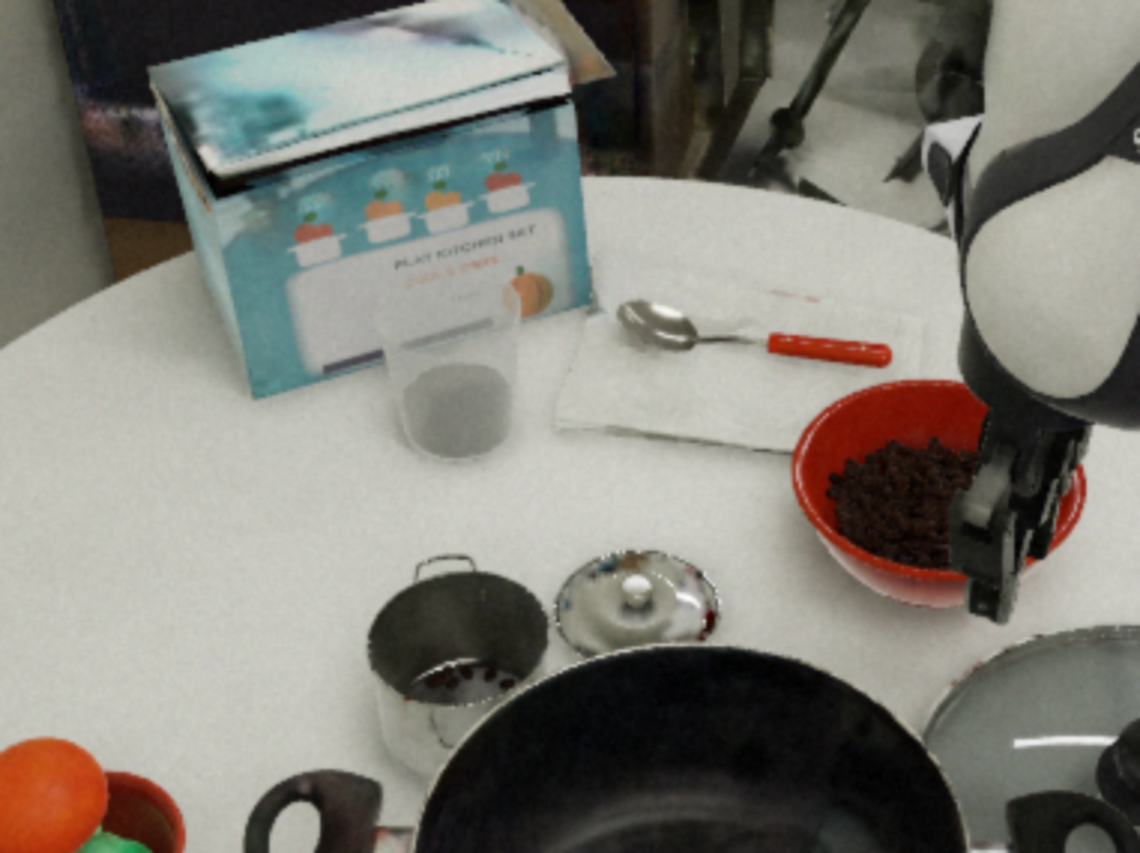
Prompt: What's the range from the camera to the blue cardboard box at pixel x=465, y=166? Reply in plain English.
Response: The depth is 50.0 inches.

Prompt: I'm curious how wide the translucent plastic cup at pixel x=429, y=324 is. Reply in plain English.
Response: 3.0 inches or so.

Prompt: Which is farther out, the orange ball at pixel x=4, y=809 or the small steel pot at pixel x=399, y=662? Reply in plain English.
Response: I think the small steel pot.

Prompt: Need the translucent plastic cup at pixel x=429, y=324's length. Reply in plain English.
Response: Best guess, 4.6 inches.

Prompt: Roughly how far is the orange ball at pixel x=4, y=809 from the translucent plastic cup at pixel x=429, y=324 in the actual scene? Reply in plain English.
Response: About 17.5 inches.

